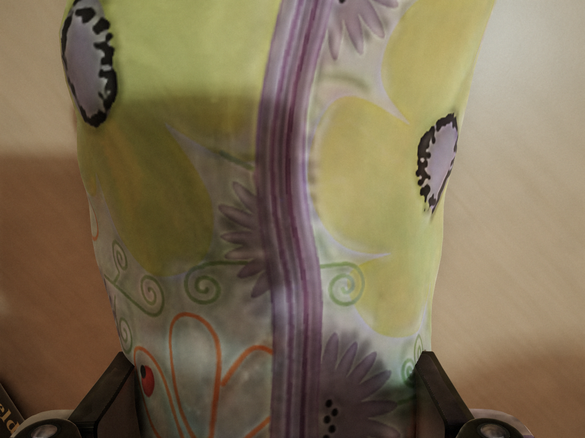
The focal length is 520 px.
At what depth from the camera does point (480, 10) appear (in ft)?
0.43

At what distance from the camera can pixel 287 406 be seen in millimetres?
115

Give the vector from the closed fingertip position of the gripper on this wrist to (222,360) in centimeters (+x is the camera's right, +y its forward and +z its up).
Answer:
(-1.0, -4.2, 1.4)

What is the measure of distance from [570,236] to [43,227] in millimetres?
231

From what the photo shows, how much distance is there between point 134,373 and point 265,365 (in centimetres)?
4.2

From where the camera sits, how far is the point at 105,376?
0.422 feet

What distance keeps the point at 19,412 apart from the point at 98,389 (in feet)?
0.52

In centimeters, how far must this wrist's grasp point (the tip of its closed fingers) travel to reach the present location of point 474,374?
12.8

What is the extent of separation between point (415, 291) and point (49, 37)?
179 mm

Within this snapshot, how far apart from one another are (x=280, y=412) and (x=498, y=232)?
151 mm

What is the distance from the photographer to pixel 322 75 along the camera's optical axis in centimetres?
11.6

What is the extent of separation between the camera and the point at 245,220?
10.9cm

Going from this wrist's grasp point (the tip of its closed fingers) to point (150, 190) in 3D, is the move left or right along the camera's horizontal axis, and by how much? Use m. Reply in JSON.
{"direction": "left", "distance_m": 0.028}

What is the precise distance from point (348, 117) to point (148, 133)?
46 mm

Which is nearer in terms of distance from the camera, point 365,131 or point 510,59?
point 365,131

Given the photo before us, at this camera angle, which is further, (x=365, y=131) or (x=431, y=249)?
(x=431, y=249)

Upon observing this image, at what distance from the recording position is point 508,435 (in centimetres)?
9.8

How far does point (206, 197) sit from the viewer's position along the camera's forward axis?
0.11m

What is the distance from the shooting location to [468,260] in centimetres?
23.0

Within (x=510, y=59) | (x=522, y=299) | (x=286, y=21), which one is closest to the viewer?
(x=286, y=21)

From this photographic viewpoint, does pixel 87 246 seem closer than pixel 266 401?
No

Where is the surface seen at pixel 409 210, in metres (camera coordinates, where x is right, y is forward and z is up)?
(0.031, 0.138, 0.002)

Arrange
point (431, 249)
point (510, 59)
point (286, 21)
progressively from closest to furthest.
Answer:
point (286, 21) < point (431, 249) < point (510, 59)

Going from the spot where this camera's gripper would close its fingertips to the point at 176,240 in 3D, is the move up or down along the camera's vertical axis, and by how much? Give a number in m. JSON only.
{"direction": "up", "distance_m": 0.039}

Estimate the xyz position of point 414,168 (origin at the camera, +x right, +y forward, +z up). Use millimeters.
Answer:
(33, 139, 14)

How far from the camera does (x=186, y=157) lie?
0.354ft

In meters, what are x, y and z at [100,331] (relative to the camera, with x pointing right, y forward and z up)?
(-0.088, 0.238, -0.052)
